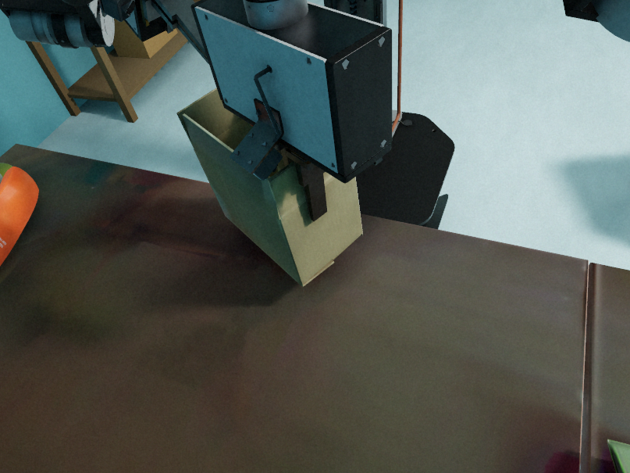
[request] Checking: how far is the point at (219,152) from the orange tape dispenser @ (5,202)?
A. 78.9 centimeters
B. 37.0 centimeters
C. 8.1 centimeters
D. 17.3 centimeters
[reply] B
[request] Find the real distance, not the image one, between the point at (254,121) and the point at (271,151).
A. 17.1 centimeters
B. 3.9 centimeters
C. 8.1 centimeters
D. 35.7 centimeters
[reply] B
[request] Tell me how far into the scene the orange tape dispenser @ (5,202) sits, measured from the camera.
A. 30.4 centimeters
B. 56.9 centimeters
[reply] B
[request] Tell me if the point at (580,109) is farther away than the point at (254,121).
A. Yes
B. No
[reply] A
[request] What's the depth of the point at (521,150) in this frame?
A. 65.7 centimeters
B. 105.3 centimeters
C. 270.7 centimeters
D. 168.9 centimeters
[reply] D
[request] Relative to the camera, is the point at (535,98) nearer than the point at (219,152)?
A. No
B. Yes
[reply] A
